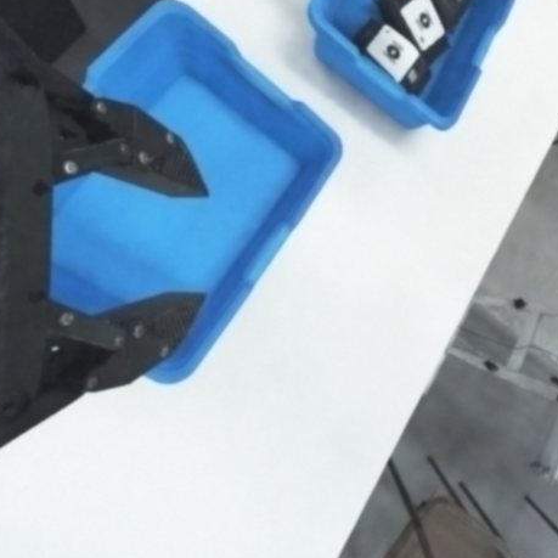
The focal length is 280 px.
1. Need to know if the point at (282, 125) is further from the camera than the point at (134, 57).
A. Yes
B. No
A
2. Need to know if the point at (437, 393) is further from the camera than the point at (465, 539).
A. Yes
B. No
A
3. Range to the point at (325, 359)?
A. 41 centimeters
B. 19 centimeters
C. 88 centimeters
A
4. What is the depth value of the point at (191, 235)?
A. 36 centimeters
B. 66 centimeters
A
